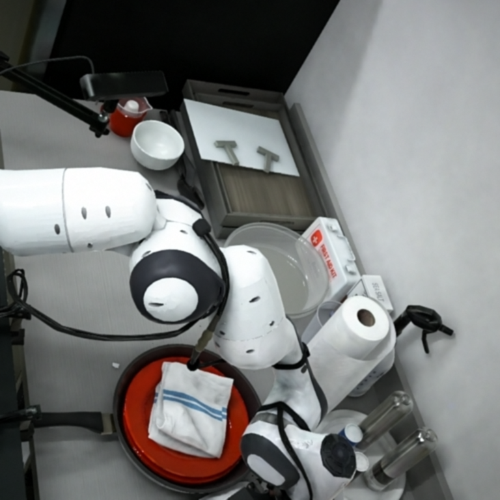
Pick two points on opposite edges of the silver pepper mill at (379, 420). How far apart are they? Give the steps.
Actual span: about 4.9 cm
Opposite edges: (371, 412), (388, 430)
Apparent span = sqrt((388 - 371)^2 + (430 - 412)^2) = 25 px
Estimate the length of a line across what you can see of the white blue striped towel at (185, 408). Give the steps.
Actual span: about 14.7 cm
Opposite edges: (153, 403), (226, 416)
Apparent span = sqrt((226 - 153)^2 + (416 - 403)^2) = 74 px
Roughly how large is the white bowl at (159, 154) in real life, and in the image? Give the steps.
Actual span: about 12.8 cm
Opposite edges: (131, 139), (182, 152)
Apparent span = sqrt((182 - 131)^2 + (152 - 139)^2) = 53 px
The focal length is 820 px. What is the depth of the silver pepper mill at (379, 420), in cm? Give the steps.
Distance from the camera = focal length * actual span / apparent span = 820 * 4.9 / 25 = 160.7 cm
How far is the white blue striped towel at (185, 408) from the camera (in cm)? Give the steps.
Distance from the camera = focal length * actual span / apparent span = 820 * 14.7 / 74 = 162.9 cm
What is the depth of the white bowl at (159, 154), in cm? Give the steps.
Distance from the camera = focal length * actual span / apparent span = 820 * 12.8 / 53 = 198.0 cm
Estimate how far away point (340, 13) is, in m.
2.093
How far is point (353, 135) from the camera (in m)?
2.018
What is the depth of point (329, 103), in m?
2.123
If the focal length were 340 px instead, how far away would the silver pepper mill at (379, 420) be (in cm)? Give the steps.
Distance from the camera = focal length * actual span / apparent span = 340 * 4.9 / 25 = 66.6 cm
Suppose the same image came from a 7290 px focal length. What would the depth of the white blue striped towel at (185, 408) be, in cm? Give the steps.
Distance from the camera = focal length * actual span / apparent span = 7290 * 14.7 / 74 = 1448.1 cm
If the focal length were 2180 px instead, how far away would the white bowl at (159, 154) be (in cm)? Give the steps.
Distance from the camera = focal length * actual span / apparent span = 2180 * 12.8 / 53 = 526.5 cm
